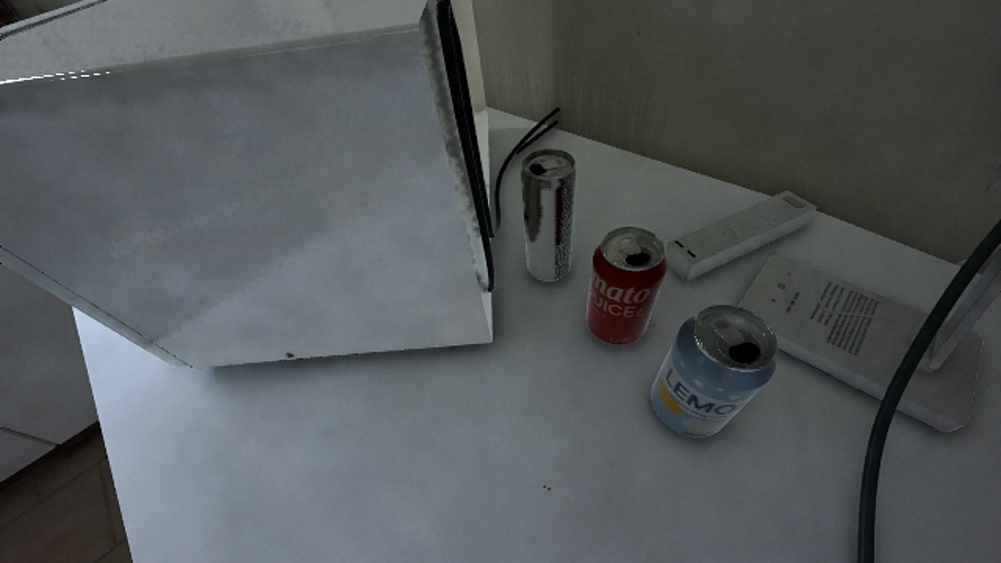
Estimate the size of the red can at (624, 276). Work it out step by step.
True span ≈ 12.6 cm
Edges: (603, 341), (641, 228)
Span in the image = sqrt((641 - 603)^2 + (341 - 228)^2) = 119 px
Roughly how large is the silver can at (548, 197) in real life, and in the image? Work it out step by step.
True span ≈ 15.8 cm
Edges: (548, 148), (548, 281)
Span in the image = 281 - 148 = 133 px
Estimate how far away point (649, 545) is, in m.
0.28
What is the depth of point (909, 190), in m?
0.43
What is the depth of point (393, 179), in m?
0.24
